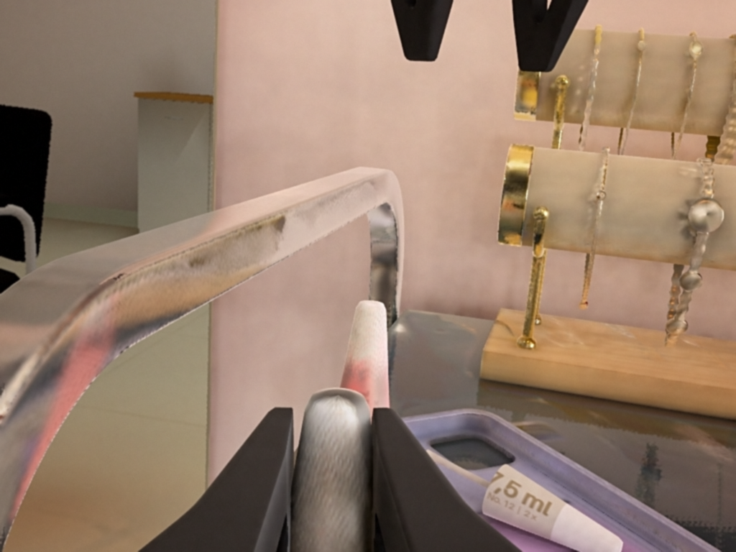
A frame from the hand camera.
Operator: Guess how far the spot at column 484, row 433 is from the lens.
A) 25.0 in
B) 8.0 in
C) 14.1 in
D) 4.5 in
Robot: C
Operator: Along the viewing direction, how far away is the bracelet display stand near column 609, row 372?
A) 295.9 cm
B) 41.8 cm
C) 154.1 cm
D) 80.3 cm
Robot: B
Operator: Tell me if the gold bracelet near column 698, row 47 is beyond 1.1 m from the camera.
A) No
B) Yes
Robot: A
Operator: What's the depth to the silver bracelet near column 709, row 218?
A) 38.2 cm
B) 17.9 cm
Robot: A
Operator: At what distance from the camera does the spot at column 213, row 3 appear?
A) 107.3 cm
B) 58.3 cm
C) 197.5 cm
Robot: B
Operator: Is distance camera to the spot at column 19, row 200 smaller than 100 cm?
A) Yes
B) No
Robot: A
